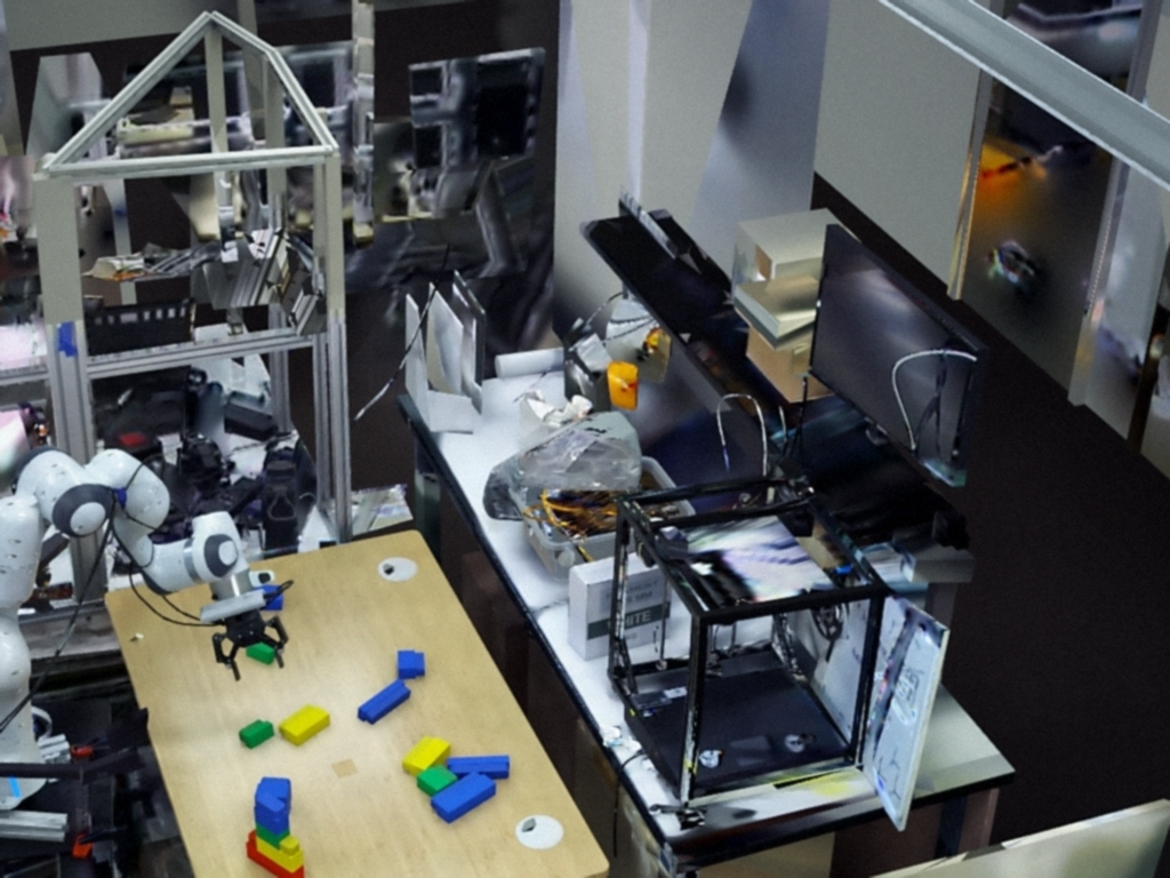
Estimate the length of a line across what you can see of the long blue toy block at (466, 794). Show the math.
Real size: about 13.0 cm
Opposite edges: (436, 813), (490, 779)
Size in the image = sqrt((490 - 436)^2 + (813 - 779)^2) = 64 px
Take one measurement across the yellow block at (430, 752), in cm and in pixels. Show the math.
Real size: about 10.0 cm
Opposite edges: (410, 773), (443, 740)
Size in the image = sqrt((443 - 410)^2 + (773 - 740)^2) = 47 px
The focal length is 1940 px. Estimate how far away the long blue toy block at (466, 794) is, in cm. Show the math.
Distance = focal length * real size / size in the image = 1940 * 13.0 / 64 = 394.1 cm
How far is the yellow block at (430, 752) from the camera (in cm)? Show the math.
Distance = focal length * real size / size in the image = 1940 * 10.0 / 47 = 412.8 cm
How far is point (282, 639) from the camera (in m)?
3.968
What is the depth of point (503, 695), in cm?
421.4
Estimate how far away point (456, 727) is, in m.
4.122
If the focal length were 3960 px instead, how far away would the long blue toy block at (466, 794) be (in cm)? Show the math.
Distance = focal length * real size / size in the image = 3960 * 13.0 / 64 = 804.4 cm
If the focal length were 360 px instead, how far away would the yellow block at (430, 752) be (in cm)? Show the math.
Distance = focal length * real size / size in the image = 360 * 10.0 / 47 = 76.6 cm
